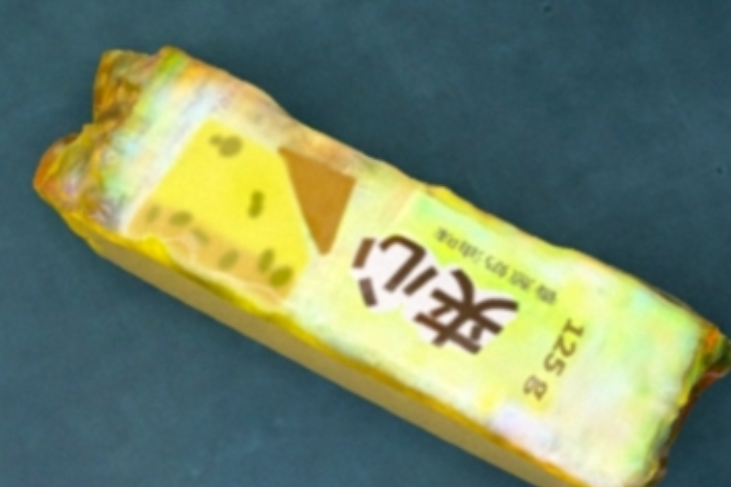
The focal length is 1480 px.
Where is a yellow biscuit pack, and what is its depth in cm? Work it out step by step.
Location: (373, 258)
Endpoints: (82, 129), (681, 428)
Size in pixels = √((681 − 82)² + (428 − 129)²) = 669 px
True size ≈ 19.3 cm
Distance = focal length × true size ÷ size in pixels = 1480 × 19.3 ÷ 669 = 42.7 cm
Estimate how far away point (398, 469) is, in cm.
45.9
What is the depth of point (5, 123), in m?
0.48
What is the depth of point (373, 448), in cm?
46.0
